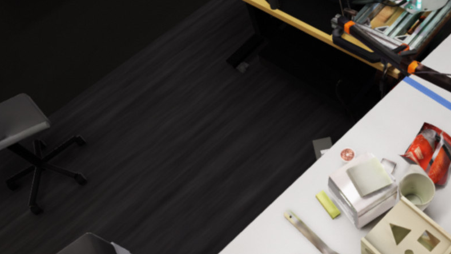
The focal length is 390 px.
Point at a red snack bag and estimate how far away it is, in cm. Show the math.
Pixel: (427, 155)
Edges: (415, 138), (450, 166)
Size in pixels = sqrt((450 - 415)^2 + (166 - 138)^2) = 45 px
Physical size ≈ 11.3 cm
Distance = focal length * physical size / size in pixels = 390 * 11.3 / 45 = 97.9 cm
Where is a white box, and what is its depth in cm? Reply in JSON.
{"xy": [374, 205], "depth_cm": 91.4}
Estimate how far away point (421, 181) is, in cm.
97.0
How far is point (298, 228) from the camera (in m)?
1.019
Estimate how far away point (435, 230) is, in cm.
84.1
